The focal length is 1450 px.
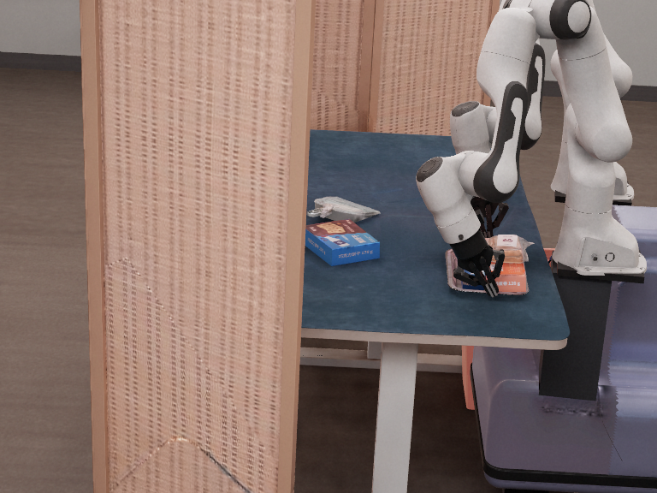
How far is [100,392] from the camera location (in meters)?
3.100

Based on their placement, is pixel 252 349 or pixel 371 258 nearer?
pixel 252 349

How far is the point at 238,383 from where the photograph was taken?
2918 millimetres

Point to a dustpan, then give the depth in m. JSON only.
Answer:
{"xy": [334, 206], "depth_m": 3.684}

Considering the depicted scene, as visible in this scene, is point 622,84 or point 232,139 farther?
point 622,84

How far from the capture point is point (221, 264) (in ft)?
9.322

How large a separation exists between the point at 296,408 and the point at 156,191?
0.512 metres

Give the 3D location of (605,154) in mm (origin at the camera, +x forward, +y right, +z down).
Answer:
(3268, 625, -208)

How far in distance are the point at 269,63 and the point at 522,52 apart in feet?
2.340

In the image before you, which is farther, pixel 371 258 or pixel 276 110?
pixel 371 258

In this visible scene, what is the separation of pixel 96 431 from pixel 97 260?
16.00 inches

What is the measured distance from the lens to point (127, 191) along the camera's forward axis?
2903 millimetres

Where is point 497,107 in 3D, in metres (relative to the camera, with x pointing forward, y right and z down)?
(3.089, 0.361, -0.297)

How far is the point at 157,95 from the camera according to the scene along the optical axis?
9.153 feet

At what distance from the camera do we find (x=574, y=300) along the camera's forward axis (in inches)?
136.54

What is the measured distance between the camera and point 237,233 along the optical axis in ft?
9.181

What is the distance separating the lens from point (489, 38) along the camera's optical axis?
3.132 metres

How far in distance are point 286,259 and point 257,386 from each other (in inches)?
11.90
